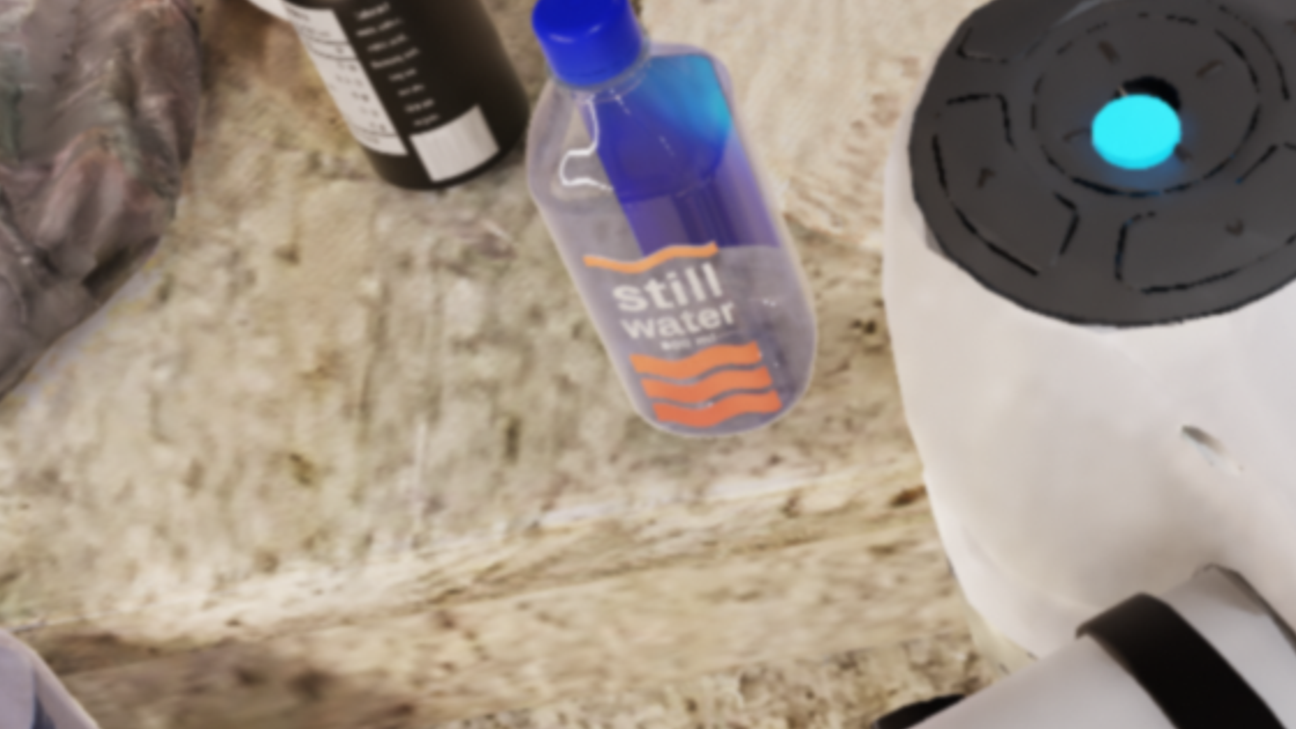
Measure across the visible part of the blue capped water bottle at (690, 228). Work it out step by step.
Physical size ≈ 7.0 cm
Edge pixels: (569, 274), (774, 197)
Size in the image = √((774 − 569)² + (274 − 197)²) = 219 px
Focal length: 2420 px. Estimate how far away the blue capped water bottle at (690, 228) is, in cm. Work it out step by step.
Distance = focal length × physical size ÷ size in the image = 2420 × 7.0 ÷ 219 = 77.4 cm
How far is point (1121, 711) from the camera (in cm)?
32.8
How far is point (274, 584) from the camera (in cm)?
81.0
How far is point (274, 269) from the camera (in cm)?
91.5
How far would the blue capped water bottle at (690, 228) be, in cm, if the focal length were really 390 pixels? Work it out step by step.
Distance = focal length × physical size ÷ size in the image = 390 × 7.0 ÷ 219 = 12.5 cm
